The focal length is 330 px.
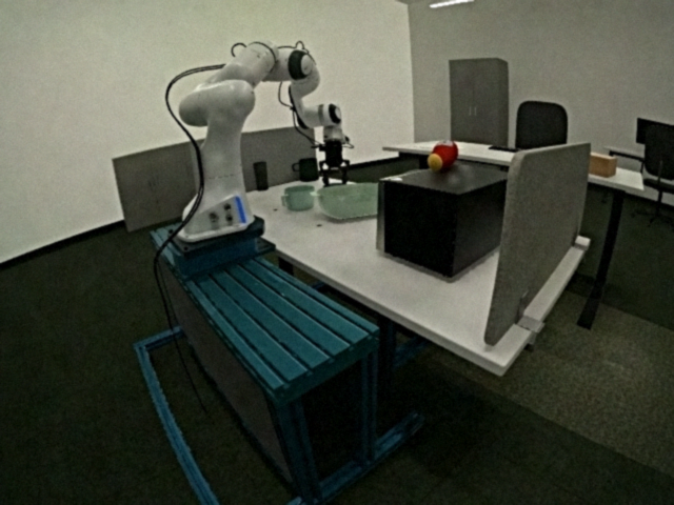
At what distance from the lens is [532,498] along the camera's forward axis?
0.65m

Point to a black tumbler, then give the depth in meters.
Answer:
[262, 181], 1.690 meters

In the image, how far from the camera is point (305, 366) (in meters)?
0.52

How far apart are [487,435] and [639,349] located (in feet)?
3.23

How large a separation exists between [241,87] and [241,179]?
9.81 inches

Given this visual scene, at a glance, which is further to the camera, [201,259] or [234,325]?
[201,259]

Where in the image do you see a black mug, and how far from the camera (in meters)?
[306,166], 1.805 meters

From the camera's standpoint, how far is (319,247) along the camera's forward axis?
3.114 ft

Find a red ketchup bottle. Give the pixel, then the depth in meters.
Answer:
[439, 159], 0.819 meters

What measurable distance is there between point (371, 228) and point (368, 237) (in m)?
0.08

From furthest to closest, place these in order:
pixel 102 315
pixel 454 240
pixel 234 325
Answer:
1. pixel 102 315
2. pixel 454 240
3. pixel 234 325

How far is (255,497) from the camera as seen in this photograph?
76.3cm

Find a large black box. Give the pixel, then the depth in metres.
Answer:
(430, 210), 0.697 metres

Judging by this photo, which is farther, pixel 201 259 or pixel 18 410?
pixel 18 410

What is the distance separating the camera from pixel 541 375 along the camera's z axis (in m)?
1.10

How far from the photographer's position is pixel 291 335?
1.911ft

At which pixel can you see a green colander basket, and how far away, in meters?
[349, 202], 1.106 meters

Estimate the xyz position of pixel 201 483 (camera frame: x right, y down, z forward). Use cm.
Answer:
(-36.9, 63.1, 69.8)

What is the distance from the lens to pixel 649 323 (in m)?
1.22

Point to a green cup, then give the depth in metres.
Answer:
[297, 194], 1.261 metres

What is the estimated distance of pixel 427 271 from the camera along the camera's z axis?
77.3cm

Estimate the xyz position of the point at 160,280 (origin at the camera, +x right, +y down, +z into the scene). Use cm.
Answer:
(-123.5, 19.5, 209.1)

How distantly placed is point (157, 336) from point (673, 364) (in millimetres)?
2451
